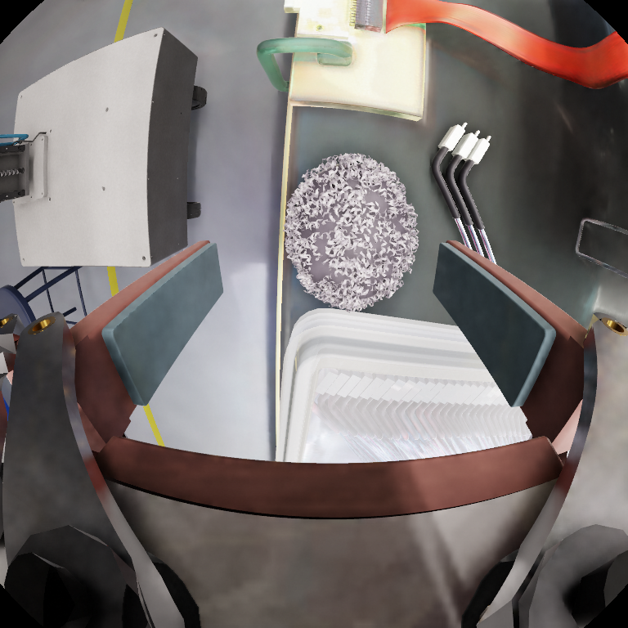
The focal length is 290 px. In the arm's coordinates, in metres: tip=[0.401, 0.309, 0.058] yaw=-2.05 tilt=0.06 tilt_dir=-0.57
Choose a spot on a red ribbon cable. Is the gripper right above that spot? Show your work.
Red ribbon cable: pixel (422, 11)
Where the gripper would land: (326, 237)
Offset right in the picture ≈ 0.058 m
Offset up in the picture ≈ 0.146 m
Picture right, in the arm's axes = (cos(yaw), sin(yaw)) = (cos(-2.05), sin(-2.05)) = (-0.461, -0.887)
Picture up, in the arm's axes = (-sin(yaw), cos(yaw)) = (0.887, -0.461)
Move = offset right · picture right + offset up · picture up = 0.058 · (-0.461, -0.887) + 0.146 · (0.887, -0.461) = (0.103, -0.119) m
Target = tip + move = (0.401, 0.309) + (0.103, -0.119) = (0.504, 0.190) m
Length of the move = √(0.103² + (-0.119)²) = 0.157 m
Lined up (within 0.02 m)? 0.157 ≥ 0.02, so no
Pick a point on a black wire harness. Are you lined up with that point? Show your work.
Black wire harness: pixel (447, 141)
Where the gripper would land: (326, 237)
Offset right in the picture ≈ 0.073 m
Offset up in the picture ≈ 0.059 m
Picture right, in the arm's axes = (cos(yaw), sin(yaw)) = (cos(-2.05), sin(-2.05)) = (-0.461, -0.887)
Picture up, in the arm's axes = (-sin(yaw), cos(yaw)) = (0.887, -0.461)
Move = offset right · picture right + offset up · picture up = 0.073 · (-0.461, -0.887) + 0.059 · (0.887, -0.461) = (0.019, -0.092) m
Target = tip + move = (0.401, 0.309) + (0.019, -0.092) = (0.420, 0.217) m
Length of the move = √(0.019² + (-0.092)²) = 0.094 m
Lined up (within 0.02 m)? 0.094 ≥ 0.02, so no
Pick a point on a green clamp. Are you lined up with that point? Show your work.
Green clamp: pixel (340, 51)
Where the gripper would land: (326, 237)
Offset right in the picture ≈ 0.009 m
Offset up in the picture ≈ 0.108 m
Picture right, in the arm's axes = (cos(yaw), sin(yaw)) = (cos(-2.05), sin(-2.05)) = (-0.461, -0.887)
Picture up, in the arm's axes = (-sin(yaw), cos(yaw)) = (0.887, -0.461)
Move = offset right · picture right + offset up · picture up = 0.009 · (-0.461, -0.887) + 0.108 · (0.887, -0.461) = (0.092, -0.058) m
Target = tip + move = (0.401, 0.309) + (0.092, -0.058) = (0.493, 0.251) m
Length of the move = √(0.092² + (-0.058)²) = 0.109 m
Lined up (within 0.02 m)? 0.109 ≥ 0.02, so no
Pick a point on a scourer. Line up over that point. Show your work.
Scourer: pixel (338, 203)
Where the gripper would land: (326, 237)
Offset right in the picture ≈ 0.006 m
Offset up in the picture ≈ 0.018 m
Picture right, in the arm's axes = (cos(yaw), sin(yaw)) = (cos(-2.05), sin(-2.05)) = (-0.461, -0.887)
Picture up, in the arm's axes = (-sin(yaw), cos(yaw)) = (0.887, -0.461)
Move = offset right · picture right + offset up · picture up = 0.006 · (-0.461, -0.887) + 0.018 · (0.887, -0.461) = (0.013, -0.014) m
Target = tip + move = (0.401, 0.309) + (0.013, -0.014) = (0.414, 0.295) m
Length of the move = √(0.013² + (-0.014)²) = 0.019 m
Lined up to begin with (within 0.02 m)? 0.019 < 0.02, so yes
